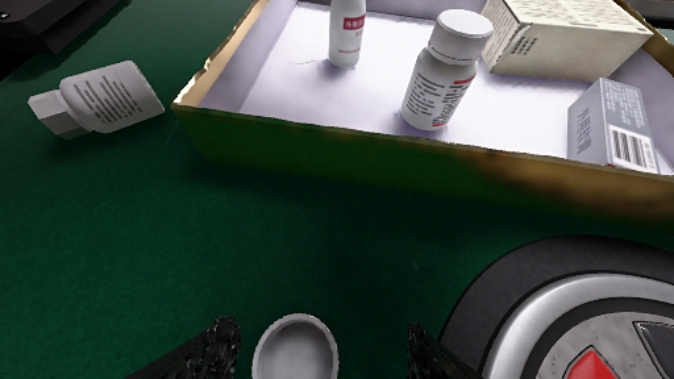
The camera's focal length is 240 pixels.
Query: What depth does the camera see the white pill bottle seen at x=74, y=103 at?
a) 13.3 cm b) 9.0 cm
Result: a)
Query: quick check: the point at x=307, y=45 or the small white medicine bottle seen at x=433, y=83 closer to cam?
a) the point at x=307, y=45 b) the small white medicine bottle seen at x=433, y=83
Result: b)
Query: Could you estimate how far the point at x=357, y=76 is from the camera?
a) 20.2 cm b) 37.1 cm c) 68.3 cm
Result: a)
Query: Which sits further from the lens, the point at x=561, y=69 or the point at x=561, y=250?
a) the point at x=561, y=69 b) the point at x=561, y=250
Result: a)
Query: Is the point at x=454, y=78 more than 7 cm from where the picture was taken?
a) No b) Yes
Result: b)
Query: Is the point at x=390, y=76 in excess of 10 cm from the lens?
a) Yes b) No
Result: a)
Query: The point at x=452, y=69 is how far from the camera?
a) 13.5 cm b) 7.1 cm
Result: a)
